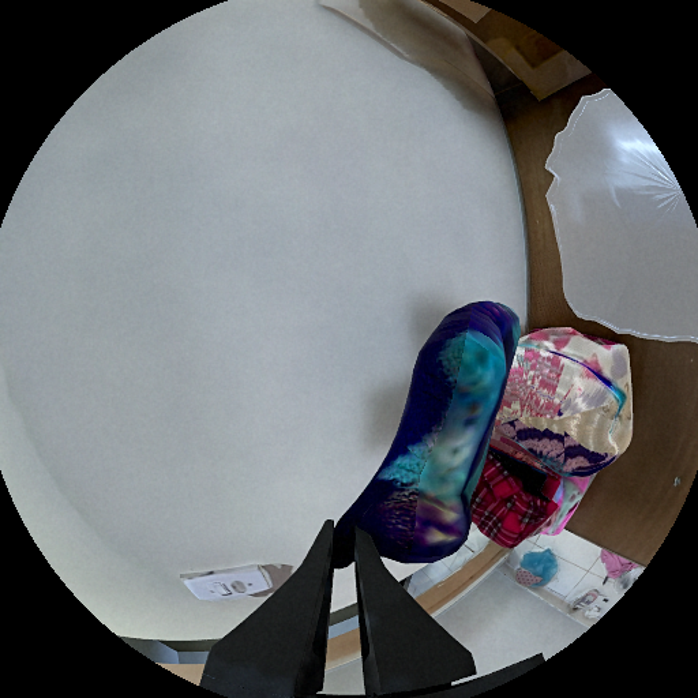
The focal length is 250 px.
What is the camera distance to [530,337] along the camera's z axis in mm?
268

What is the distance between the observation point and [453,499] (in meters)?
0.079

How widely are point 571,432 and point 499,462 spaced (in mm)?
104

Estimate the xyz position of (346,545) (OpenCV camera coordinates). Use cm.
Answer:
(-0.1, 7.7, 7.9)

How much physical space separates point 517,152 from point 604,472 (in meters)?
0.596

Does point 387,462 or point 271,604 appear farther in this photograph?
point 387,462

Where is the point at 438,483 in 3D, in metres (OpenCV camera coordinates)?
(0.033, 0.050, 0.081)

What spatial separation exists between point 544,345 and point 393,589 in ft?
1.015

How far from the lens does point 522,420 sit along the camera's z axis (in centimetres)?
27.3

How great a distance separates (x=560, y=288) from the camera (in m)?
0.310

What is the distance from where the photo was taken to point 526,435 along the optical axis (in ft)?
0.877

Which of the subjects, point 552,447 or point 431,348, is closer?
point 431,348

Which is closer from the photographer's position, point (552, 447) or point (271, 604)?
point (271, 604)

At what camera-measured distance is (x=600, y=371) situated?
0.183 meters

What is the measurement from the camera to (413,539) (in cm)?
6.6

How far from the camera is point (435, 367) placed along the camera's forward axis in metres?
0.082

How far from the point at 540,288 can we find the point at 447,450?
1.384 ft

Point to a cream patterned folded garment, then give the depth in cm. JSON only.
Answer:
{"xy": [582, 383], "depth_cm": 20.2}
